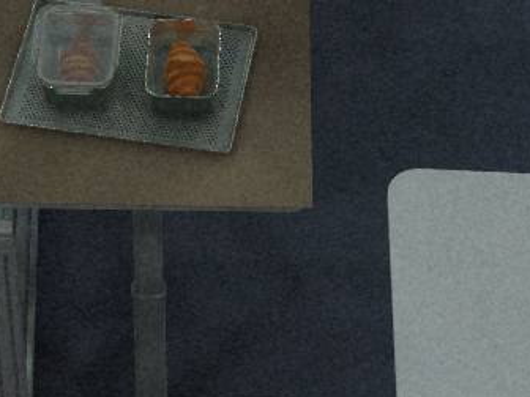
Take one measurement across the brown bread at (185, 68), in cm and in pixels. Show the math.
Real size ~ 6.9 cm
Endpoints: (165, 68), (205, 68)
Size in pixels = 205 - 165 = 40 px
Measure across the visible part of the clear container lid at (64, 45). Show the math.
Real size ~ 15.1 cm
Endpoints: (33, 42), (119, 51)
Size in pixels = sqrt((119 - 33)**2 + (51 - 42)**2) = 86 px
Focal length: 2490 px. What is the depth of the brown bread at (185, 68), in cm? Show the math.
Distance = focal length * real size / size in pixels = 2490 * 6.9 / 40 = 429.5 cm
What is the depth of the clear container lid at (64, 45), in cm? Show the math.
Distance = focal length * real size / size in pixels = 2490 * 15.1 / 86 = 437.2 cm
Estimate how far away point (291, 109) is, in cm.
438.7
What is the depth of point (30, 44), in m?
4.448
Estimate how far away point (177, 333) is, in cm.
516.4
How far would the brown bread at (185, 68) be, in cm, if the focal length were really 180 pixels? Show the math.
Distance = focal length * real size / size in pixels = 180 * 6.9 / 40 = 31.1 cm
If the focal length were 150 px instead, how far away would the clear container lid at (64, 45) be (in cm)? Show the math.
Distance = focal length * real size / size in pixels = 150 * 15.1 / 86 = 26.3 cm
